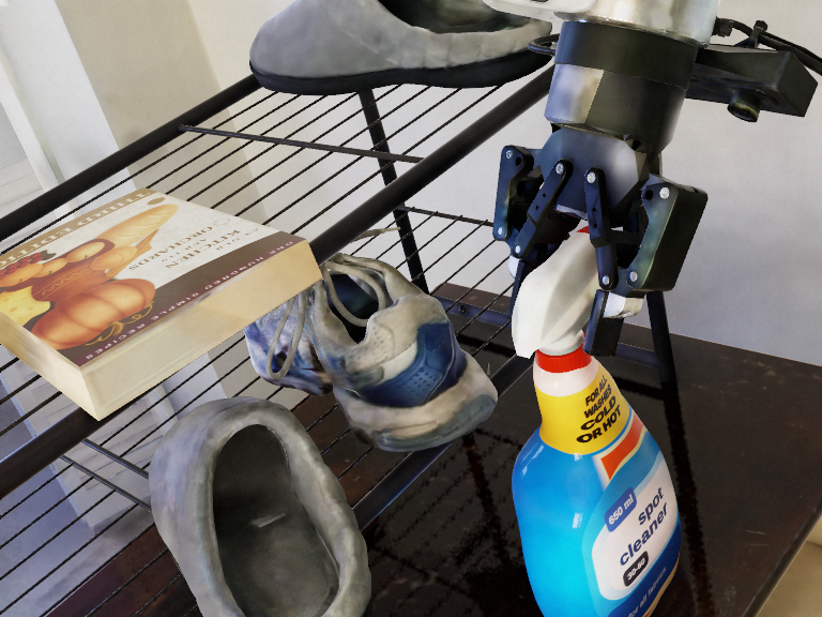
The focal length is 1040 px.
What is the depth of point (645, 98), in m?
0.554
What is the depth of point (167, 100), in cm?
166.2
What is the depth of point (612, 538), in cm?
63.9
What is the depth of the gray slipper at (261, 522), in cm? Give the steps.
Actual span ≈ 10.1 cm
Endpoints: (176, 565), (340, 483)
Span in pixels = √((340 − 176)² + (565 − 483)²) = 183 px
Distance from the camera = focal length × actual span ÷ span in pixels = 1040 × 10.1 ÷ 183 = 57.4 cm
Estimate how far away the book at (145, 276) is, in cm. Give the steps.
Actual span ≈ 13.8 cm
Endpoints: (18, 358), (239, 217)
Span in pixels = √((239 − 18)² + (358 − 217)²) = 262 px
Distance from the camera = focal length × actual span ÷ span in pixels = 1040 × 13.8 ÷ 262 = 54.8 cm
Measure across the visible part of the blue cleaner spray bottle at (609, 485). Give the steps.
Actual span ≈ 10.8 cm
Endpoints: (511, 485), (671, 485)
Span in pixels = 671 − 511 = 160 px
